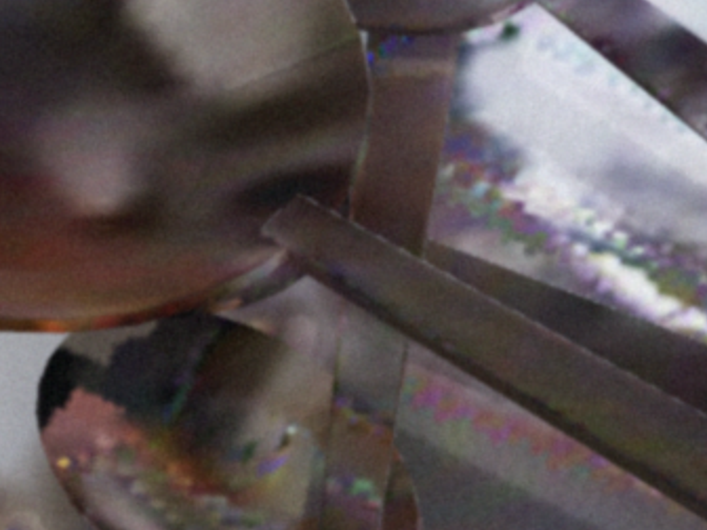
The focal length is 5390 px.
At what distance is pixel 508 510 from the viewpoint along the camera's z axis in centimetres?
49.2

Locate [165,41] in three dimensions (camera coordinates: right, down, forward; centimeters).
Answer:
(-1.8, -2.1, 50.8)

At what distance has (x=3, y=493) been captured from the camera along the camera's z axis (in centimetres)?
49.5

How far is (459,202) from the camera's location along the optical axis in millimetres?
511

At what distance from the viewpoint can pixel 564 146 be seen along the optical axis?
514 millimetres

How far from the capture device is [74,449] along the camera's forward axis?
0.491 metres

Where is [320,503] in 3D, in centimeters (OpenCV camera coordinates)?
(-0.3, 2.1, 48.3)

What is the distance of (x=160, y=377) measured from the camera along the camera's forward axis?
1.629 feet

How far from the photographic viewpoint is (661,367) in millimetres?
492

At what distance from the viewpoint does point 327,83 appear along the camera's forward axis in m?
0.499

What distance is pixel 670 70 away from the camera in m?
0.499

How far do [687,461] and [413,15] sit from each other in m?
0.060

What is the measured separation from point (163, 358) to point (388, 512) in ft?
0.088

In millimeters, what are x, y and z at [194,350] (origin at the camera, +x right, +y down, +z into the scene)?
(-15, 8, 497)
